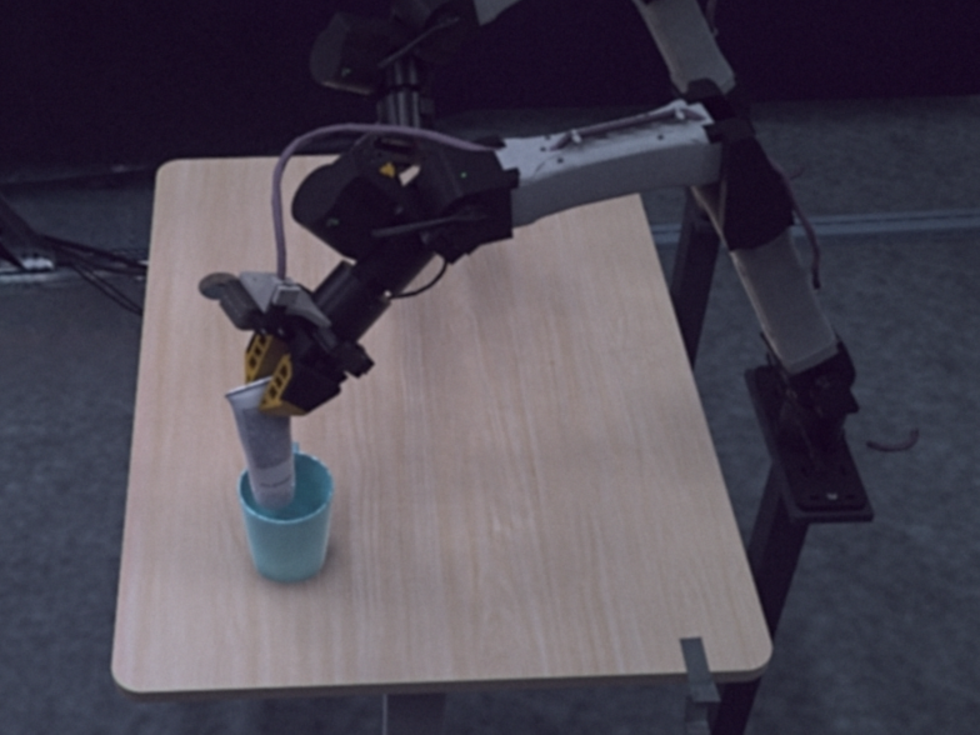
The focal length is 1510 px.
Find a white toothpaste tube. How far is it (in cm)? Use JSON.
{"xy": [270, 433], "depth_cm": 131.3}
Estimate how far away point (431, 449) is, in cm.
156.4
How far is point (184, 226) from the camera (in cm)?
183.9
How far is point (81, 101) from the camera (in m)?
2.864
